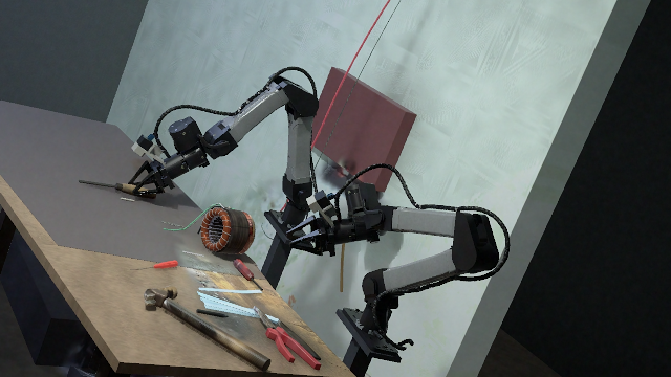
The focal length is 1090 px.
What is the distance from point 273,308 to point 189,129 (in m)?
0.58

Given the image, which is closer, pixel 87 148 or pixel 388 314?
pixel 388 314

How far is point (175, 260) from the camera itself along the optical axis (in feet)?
8.11

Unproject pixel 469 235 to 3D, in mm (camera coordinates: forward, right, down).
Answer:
(2291, 282, 98)

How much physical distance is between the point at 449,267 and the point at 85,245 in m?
0.79

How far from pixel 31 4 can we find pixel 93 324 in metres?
2.79

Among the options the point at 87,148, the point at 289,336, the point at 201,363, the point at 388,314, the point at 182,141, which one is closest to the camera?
the point at 201,363

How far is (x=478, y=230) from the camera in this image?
7.777ft

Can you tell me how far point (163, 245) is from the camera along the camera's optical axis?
2.53 m

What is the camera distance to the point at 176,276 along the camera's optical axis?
238.1 centimetres

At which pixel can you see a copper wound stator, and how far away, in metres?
[234,227], 2.580 metres

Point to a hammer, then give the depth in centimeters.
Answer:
[240, 348], 209.8 centimeters

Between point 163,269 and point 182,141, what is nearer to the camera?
point 163,269

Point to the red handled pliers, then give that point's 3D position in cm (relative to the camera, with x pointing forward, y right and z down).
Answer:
(273, 334), at (224.6, -12.9, 30.3)

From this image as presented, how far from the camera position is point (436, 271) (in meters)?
2.36

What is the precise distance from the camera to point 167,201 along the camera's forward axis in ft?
9.37

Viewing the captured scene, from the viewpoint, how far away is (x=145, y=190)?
2.80 metres

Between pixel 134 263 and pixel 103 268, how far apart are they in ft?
0.35

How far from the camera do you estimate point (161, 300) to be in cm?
218.0

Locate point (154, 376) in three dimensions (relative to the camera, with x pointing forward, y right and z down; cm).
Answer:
(319.6, -53.2, 55.4)
